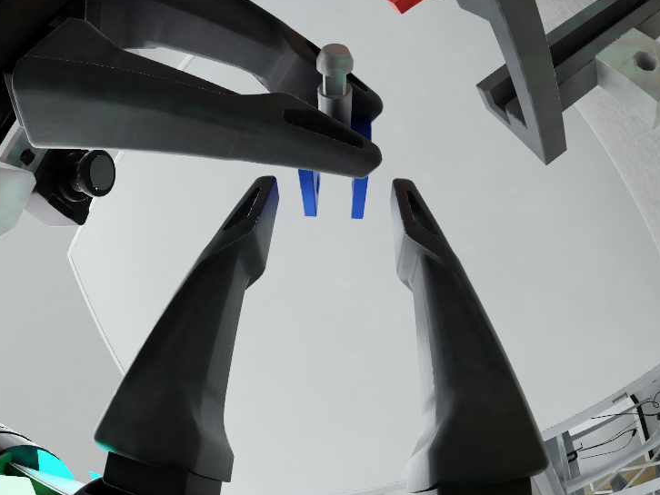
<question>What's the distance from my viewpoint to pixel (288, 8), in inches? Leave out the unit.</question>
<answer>23.8</answer>
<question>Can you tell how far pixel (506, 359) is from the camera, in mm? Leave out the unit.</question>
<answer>49</answer>
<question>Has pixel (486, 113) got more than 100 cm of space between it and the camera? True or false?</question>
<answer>false</answer>
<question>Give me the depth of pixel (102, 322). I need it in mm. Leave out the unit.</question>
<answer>1063</answer>
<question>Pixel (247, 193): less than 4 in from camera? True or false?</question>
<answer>true</answer>
